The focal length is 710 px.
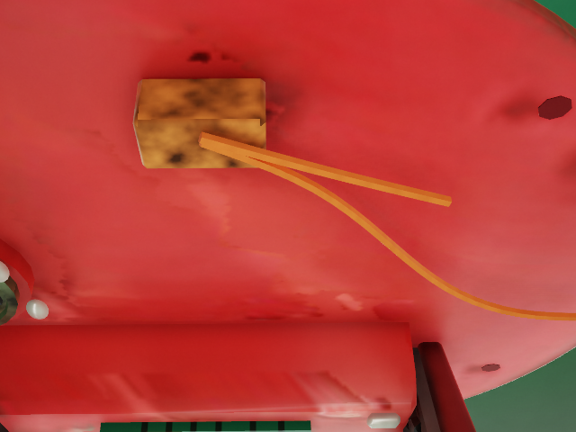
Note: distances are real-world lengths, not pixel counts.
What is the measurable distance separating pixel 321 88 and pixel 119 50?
0.76 inches

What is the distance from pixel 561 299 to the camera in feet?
0.350

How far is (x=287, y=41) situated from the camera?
0.064 meters

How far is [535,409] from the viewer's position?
40.9cm

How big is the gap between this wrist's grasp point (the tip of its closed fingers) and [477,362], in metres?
0.047

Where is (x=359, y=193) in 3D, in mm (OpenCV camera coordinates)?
(8, -3, 83)

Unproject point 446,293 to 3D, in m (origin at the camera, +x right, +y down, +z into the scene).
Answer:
(0.023, 0.011, 0.104)

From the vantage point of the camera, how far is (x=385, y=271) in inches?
3.87

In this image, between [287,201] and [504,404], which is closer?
[287,201]

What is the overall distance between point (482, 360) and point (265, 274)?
0.161 ft

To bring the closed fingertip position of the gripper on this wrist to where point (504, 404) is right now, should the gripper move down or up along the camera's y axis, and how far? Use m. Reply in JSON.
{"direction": "down", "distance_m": 0.073}

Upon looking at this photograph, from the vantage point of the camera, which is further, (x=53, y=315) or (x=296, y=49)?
(x=53, y=315)

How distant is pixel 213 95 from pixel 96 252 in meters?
0.036

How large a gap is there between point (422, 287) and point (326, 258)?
1.7 cm

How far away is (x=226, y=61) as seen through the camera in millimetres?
65

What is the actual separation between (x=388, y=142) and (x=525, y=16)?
0.019 m

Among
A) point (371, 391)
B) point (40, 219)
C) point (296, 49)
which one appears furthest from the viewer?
point (371, 391)

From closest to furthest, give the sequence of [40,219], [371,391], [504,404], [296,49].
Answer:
[296,49] → [40,219] → [371,391] → [504,404]

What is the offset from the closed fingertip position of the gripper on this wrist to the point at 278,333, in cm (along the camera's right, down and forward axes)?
(1.2, -1.4, -1.4)

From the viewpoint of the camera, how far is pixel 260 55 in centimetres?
6.5

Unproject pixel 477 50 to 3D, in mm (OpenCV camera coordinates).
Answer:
(17, -15, 65)

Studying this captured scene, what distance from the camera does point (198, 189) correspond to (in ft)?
0.268

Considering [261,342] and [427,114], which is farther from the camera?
[261,342]

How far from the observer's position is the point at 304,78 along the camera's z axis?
0.067m

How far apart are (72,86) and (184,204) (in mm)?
22

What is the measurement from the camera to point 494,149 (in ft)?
0.253

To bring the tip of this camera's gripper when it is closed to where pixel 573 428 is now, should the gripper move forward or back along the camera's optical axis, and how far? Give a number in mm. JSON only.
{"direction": "forward", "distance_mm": 313}
